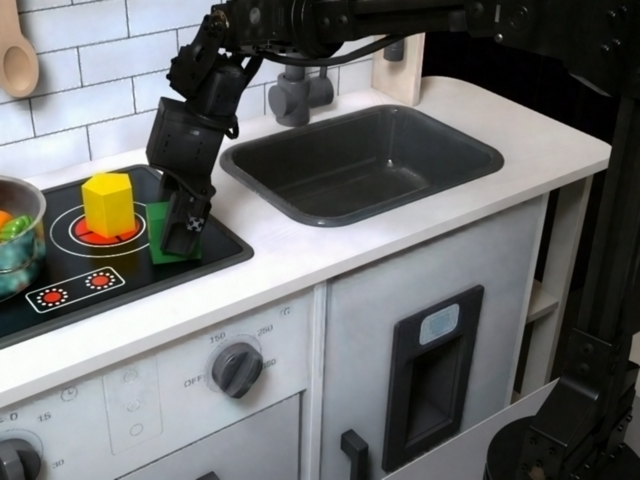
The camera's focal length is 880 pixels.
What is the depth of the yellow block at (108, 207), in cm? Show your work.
Physical size ≈ 5.2 cm
Edge pixels: (104, 173), (112, 236)
Apparent size = sqrt((112 - 104)^2 + (236 - 173)^2) = 64 px
Distance = focal length * physical size / apparent size = 880 * 5.2 / 64 = 71.5 cm
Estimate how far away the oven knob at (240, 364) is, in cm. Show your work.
Physical size ≈ 4.0 cm
Edge pixels: (218, 387), (256, 350)
Apparent size = sqrt((256 - 218)^2 + (387 - 350)^2) = 53 px
Distance = focal length * physical size / apparent size = 880 * 4.0 / 53 = 66.4 cm
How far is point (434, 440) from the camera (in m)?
0.91
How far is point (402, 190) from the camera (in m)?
0.92
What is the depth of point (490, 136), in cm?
89.9
